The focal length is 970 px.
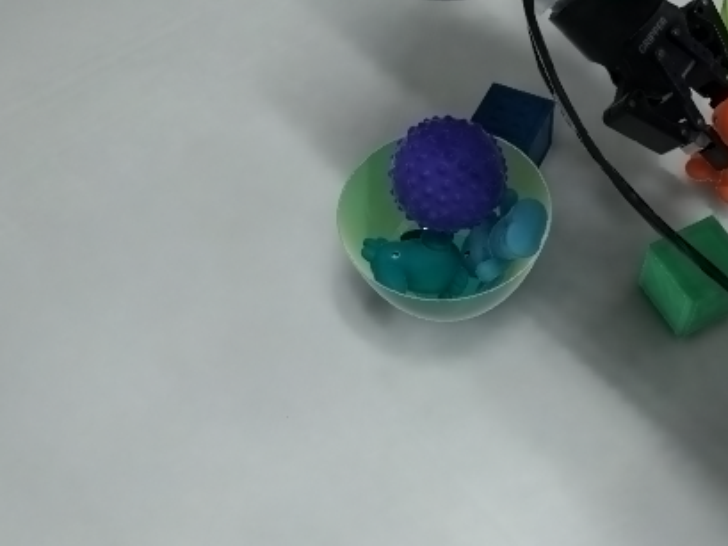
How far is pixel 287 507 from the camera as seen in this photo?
668 millimetres

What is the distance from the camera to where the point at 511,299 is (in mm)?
735

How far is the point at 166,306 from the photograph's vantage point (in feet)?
2.522

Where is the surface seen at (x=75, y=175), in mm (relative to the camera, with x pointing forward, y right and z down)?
(853, -249, -84)

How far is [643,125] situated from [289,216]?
0.953 feet

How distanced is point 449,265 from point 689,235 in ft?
0.565

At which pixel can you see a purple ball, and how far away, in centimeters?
(467, 168), 66.0 centimeters

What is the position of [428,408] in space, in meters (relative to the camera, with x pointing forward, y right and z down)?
(0.695, 0.046, 0.098)

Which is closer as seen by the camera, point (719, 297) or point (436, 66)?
point (719, 297)

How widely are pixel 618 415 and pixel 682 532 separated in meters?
0.091

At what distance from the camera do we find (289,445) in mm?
693

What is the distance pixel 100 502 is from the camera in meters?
0.687

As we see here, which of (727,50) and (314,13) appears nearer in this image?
(727,50)

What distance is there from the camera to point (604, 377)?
2.267 ft

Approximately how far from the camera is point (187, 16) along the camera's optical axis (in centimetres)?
94.4

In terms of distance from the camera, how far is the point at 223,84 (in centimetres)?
89.1

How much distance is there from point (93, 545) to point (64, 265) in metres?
0.241

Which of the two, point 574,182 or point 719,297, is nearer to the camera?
point 719,297
